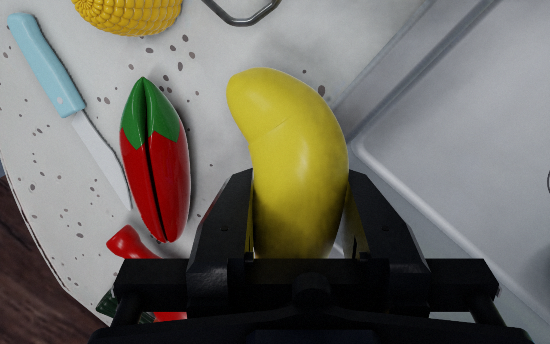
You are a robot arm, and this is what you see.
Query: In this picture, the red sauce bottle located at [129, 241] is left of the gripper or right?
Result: left
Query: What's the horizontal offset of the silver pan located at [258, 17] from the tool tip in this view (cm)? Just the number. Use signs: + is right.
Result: -1.4
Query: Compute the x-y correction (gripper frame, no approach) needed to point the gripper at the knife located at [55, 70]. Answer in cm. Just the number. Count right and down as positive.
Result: (-11.5, -2.4)
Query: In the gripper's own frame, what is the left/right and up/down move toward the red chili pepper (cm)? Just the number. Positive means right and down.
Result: (-6.4, -0.1)
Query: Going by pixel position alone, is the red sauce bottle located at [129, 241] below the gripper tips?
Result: yes
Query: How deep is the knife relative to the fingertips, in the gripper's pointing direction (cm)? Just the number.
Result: 7.6
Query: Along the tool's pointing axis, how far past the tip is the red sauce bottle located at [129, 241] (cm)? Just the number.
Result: 4.9
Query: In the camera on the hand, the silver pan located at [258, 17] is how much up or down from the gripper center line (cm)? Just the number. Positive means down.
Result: -5.8
